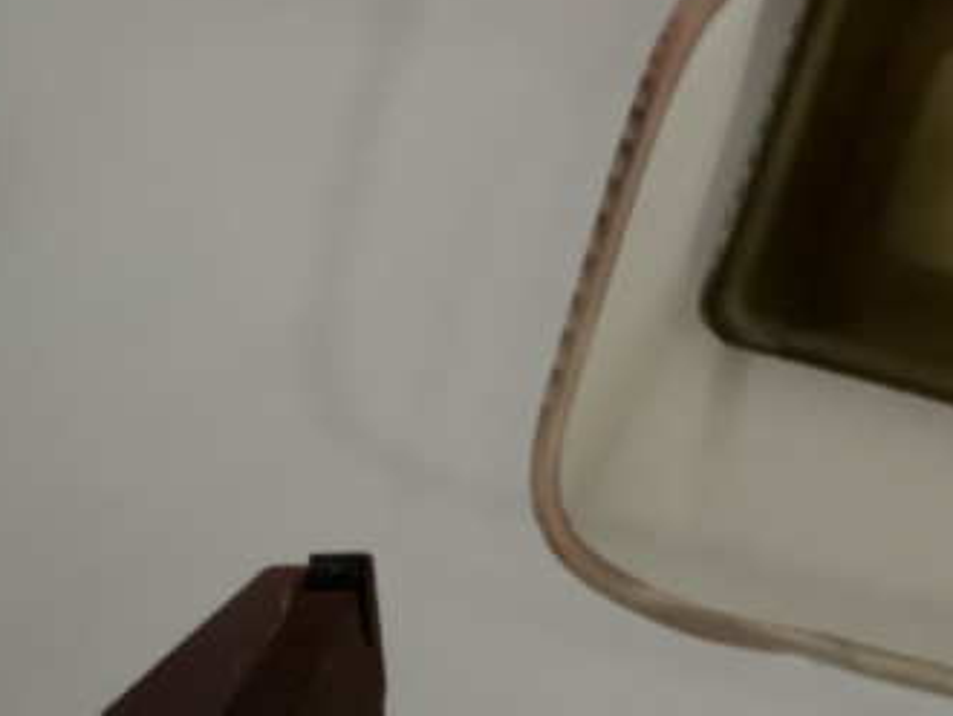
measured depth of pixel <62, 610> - 0.265 m.
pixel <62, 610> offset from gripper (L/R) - Left by 0.090 m.
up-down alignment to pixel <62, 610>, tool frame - Down by 0.117 m.
